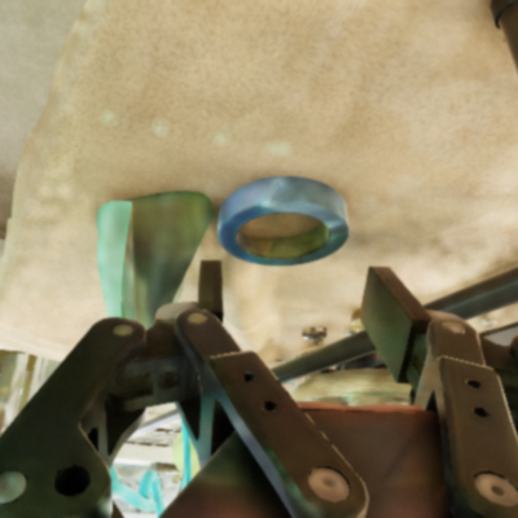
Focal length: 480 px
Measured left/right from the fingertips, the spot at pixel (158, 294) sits 64 mm to the left.
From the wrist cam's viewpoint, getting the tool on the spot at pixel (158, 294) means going down.
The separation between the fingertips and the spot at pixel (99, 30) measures 185 mm.
